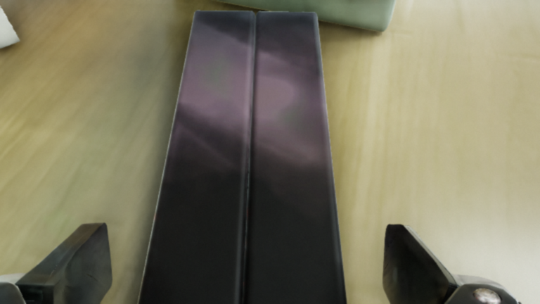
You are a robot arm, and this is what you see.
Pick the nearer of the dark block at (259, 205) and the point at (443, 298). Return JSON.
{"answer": "point at (443, 298)"}
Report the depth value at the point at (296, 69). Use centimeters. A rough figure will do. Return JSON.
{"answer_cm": 19}
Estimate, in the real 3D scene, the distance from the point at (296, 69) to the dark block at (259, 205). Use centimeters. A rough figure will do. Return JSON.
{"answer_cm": 7}
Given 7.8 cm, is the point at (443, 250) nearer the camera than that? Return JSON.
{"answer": false}
